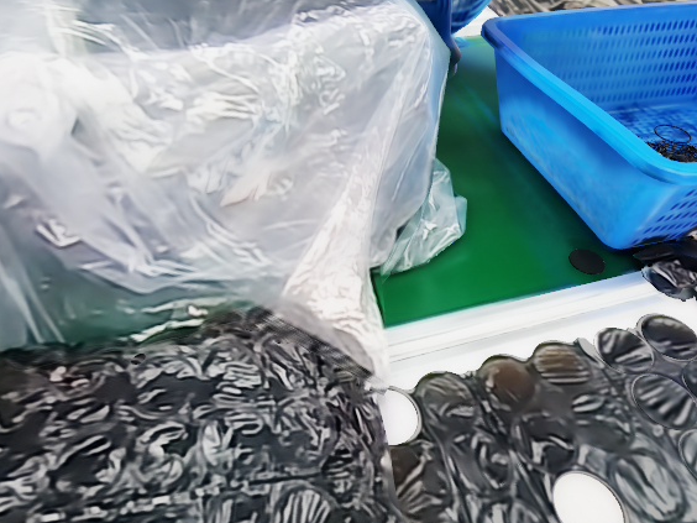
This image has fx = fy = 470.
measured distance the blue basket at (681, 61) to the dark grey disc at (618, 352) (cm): 45
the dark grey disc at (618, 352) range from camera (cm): 34
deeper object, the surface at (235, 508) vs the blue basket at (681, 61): blue basket at (681, 61)
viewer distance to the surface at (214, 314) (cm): 31
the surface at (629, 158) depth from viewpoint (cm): 33
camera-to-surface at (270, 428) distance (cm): 28
